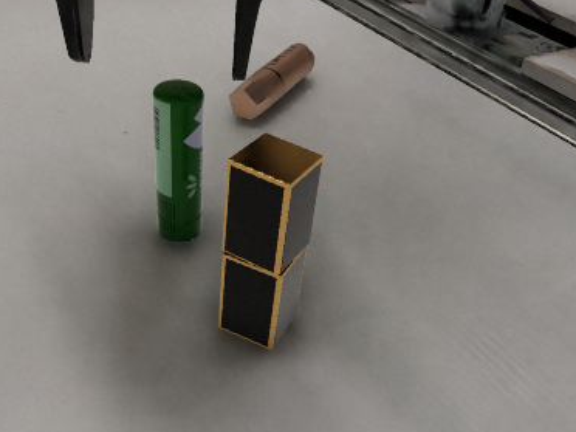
Are the camera and the point at (81,152) separated by more than 70 cm?
no
Please give distance of the brown copper lipstick tube at pixel (253,96) from the point at (112,429). Report lengths in centimeters.
~21.2 cm
please estimate depth for the brown copper lipstick tube at pixel (253,96)
Report lengths in centimeters.
It's 36.8 cm away.
Camera-to-point at (24,324) range, in centimeters?
Estimated at 23.9 cm.
Which has the larger depth value, the point at (112,429) or the point at (3,123)?
My answer is the point at (3,123).
